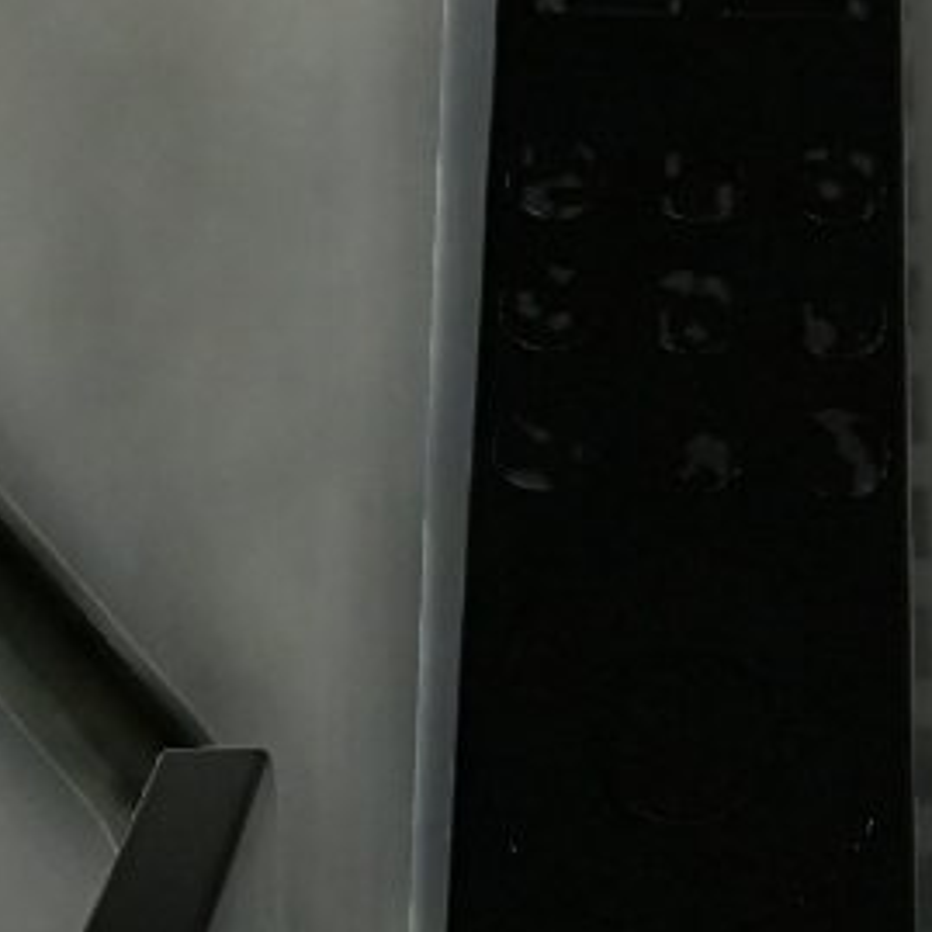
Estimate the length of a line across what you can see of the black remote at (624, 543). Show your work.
Physical span ≈ 3.3 cm
Endpoints: (464, 543), (911, 543)
Span in pixels = 911 - 464 = 447 px
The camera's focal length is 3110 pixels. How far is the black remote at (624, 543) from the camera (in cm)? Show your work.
Depth = focal length · physical span / span in pixels = 3110 · 3.3 / 447 = 23.0 cm
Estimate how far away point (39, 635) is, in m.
0.25
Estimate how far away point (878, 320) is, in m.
0.24
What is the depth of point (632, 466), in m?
0.23
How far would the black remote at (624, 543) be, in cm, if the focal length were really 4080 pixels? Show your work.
Depth = focal length · physical span / span in pixels = 4080 · 3.3 / 447 = 30.1 cm
